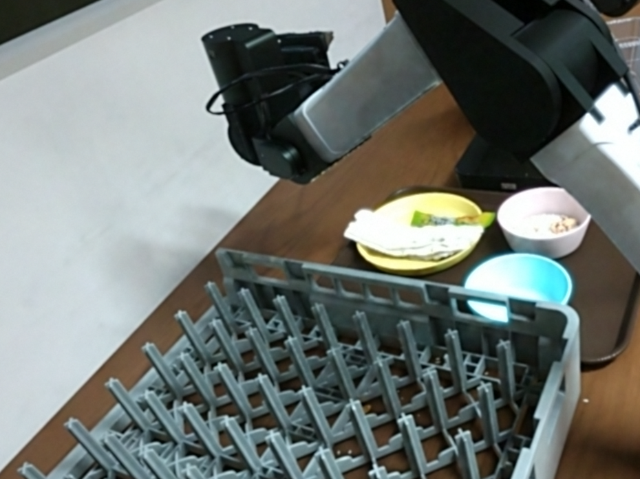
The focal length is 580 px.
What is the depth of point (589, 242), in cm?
77.4
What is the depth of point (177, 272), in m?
0.880
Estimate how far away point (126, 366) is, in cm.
76.0
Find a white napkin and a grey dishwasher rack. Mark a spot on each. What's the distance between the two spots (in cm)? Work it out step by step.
White napkin: pixel (433, 247), depth ≈ 78.3 cm
Grey dishwasher rack: pixel (548, 357), depth ≈ 59.1 cm
Gap across the image ≈ 16.6 cm
Depth gap = 78.3 − 59.1 = 19.2 cm
Straight-line distance = √(gap across the image² + depth gap²) = √(16.6² + 19.2²) = 25.4 cm
